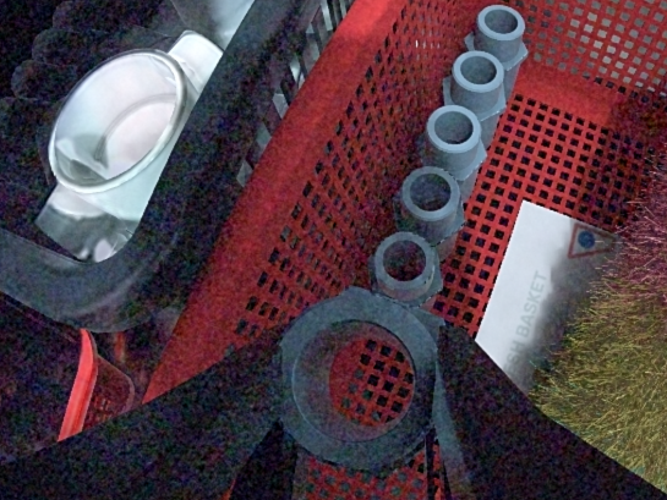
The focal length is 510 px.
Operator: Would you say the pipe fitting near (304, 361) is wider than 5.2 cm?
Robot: no
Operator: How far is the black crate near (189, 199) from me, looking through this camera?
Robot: around 12.6 cm
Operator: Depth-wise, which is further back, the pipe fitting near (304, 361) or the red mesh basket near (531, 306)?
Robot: the red mesh basket
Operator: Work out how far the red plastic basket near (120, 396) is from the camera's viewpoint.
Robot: around 32.0 cm
